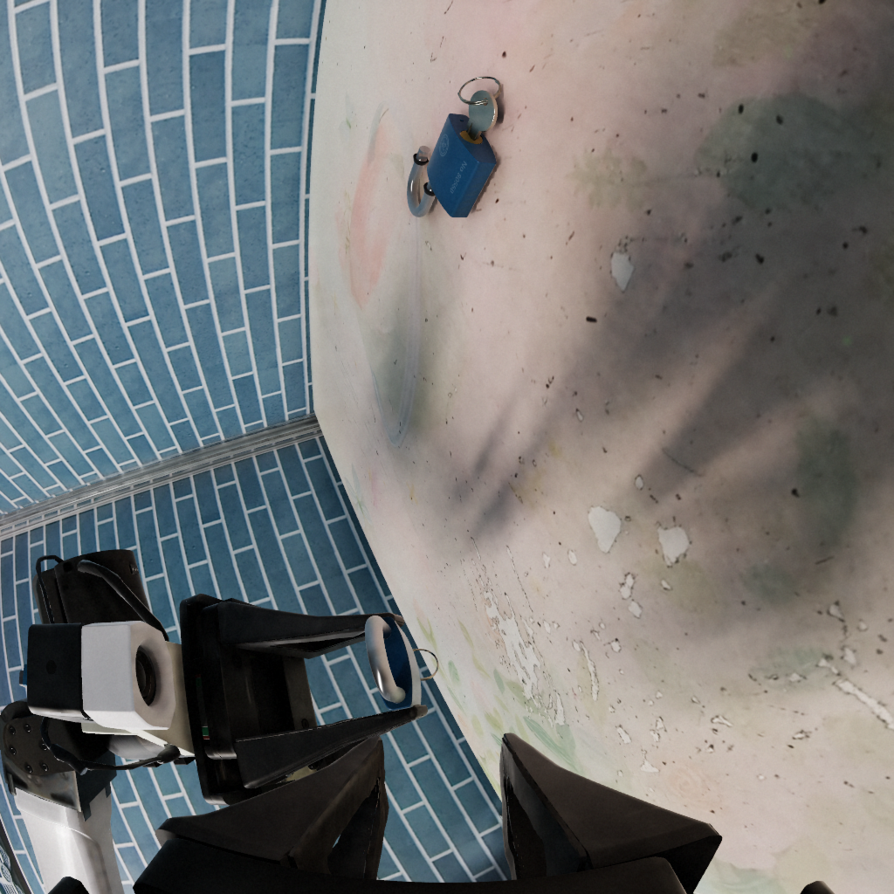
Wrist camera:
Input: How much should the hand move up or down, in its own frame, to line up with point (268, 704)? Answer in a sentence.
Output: In the gripper's own frame, the vertical correction needed to align with point (268, 704) is 34 millimetres down.
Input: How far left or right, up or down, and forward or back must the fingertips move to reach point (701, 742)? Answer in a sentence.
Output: Relative to the gripper's fingertips, point (701, 742) is positioned 110 millimetres to the right, 36 millimetres down and 33 millimetres forward.
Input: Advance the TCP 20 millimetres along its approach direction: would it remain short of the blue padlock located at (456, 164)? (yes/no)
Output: yes
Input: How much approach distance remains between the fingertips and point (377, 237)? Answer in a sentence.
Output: The remaining forward travel before the fingers are even with point (377, 237) is 178 millimetres.
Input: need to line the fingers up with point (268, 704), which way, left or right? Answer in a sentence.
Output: Aligning the TCP with point (268, 704) requires a shift to the left.
